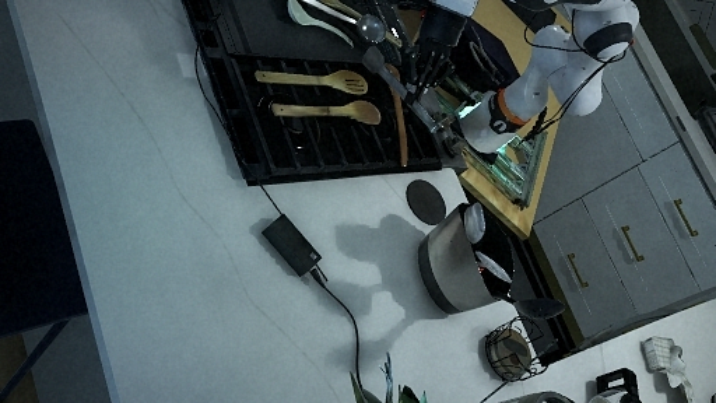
The distance from the camera to point (x=211, y=11) exceeds that to the potted plant at (x=388, y=379) by 0.4 metres.
The 3D distance between the black power adapter at (x=281, y=230) and the slotted wooden utensil at (x=341, y=86) comes to 0.4 metres.
The black power adapter at (x=281, y=230) appears at a camera distance of 1.3 metres.
Between the whitish crumpled cloth at (x=677, y=350) and the stovetop grate at (x=379, y=151), the more distant from the lens is the whitish crumpled cloth.
From the lens, the brown wooden spoon at (x=403, y=146) is about 1.6 metres away.
The slotted wooden utensil at (x=341, y=86) is at a depth of 1.6 metres.
